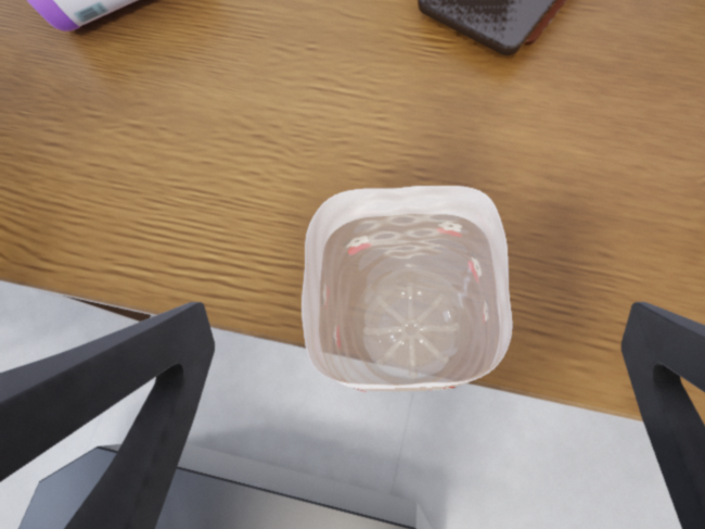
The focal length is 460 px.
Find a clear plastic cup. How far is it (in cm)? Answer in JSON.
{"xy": [370, 268], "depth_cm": 21.9}
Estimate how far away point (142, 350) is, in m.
0.083
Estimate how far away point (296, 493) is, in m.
0.679
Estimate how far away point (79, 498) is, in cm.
65.7
